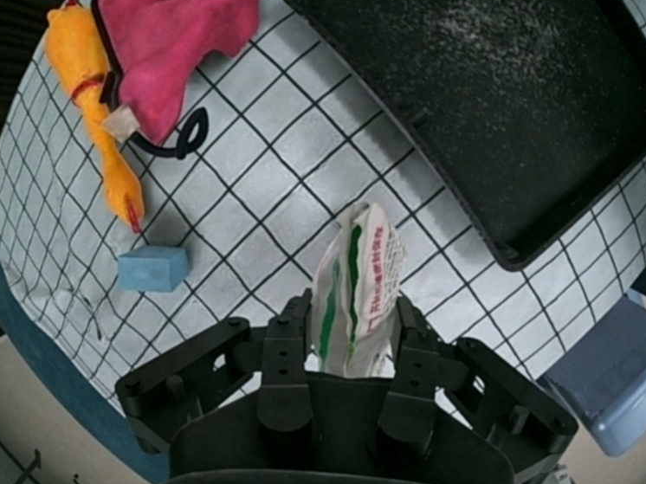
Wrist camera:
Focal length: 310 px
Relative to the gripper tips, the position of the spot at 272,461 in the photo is lower.
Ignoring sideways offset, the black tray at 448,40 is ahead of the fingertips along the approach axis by 95 mm.
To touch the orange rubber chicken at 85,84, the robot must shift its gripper 239 mm left, 175 mm up and 55 mm forward.
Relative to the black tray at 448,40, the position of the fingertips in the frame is lower.
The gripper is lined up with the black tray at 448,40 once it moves 70 mm right and 183 mm up.
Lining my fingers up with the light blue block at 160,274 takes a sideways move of 144 mm left.
